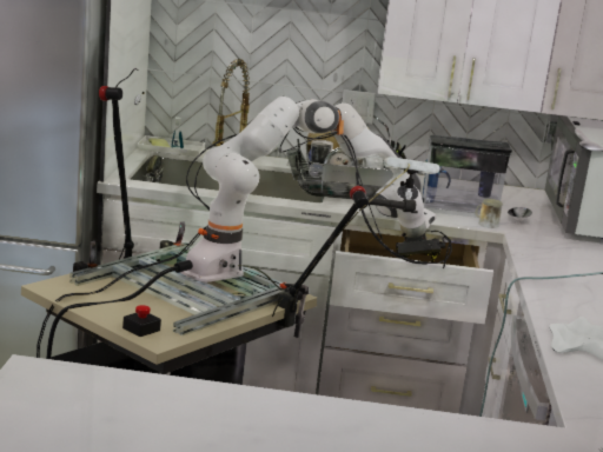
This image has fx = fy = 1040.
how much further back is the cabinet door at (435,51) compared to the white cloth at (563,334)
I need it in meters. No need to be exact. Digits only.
1.0

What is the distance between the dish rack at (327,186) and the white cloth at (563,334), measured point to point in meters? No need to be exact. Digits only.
1.3

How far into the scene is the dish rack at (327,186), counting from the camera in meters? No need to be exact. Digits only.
3.9

